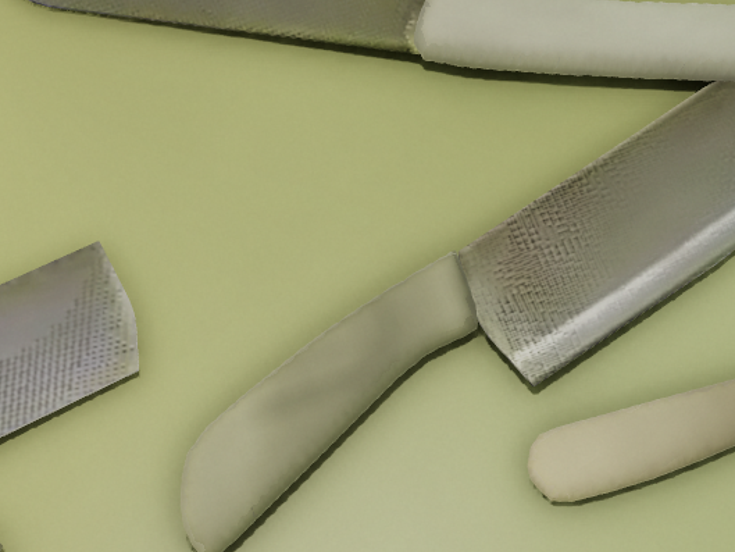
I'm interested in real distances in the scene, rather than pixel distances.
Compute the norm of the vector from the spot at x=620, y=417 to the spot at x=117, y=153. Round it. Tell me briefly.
~19 cm
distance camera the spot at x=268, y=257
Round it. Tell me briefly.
Estimated at 65 cm.
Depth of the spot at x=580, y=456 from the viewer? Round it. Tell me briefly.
Maybe 62 cm.
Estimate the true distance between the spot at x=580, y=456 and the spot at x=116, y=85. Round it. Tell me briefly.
Looks like 21 cm.
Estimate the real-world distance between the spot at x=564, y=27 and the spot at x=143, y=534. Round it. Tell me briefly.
roughly 22 cm
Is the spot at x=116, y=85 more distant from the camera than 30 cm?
yes
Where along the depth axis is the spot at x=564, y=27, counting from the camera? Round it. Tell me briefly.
About 65 cm from the camera.
